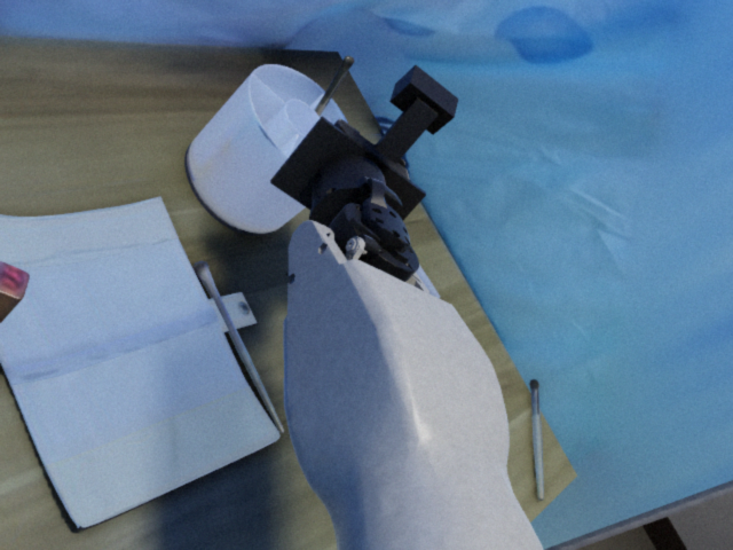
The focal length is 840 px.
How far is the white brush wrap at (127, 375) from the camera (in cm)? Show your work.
Actual size ≈ 22.5 cm
Edges: (52, 215), (179, 487)
Size in the image = sqrt((179 - 52)^2 + (487 - 215)^2) = 300 px
Distance = focal length * actual size / size in the image = 840 * 22.5 / 300 = 63.0 cm
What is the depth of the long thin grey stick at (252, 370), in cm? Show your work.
Actual size ≈ 16.2 cm
Edges: (198, 262), (283, 432)
Size in the image = sqrt((283 - 198)^2 + (432 - 262)^2) = 190 px
Distance = focal length * actual size / size in the image = 840 * 16.2 / 190 = 71.6 cm
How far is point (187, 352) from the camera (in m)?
0.664
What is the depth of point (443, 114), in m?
0.608
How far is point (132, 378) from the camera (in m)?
0.616
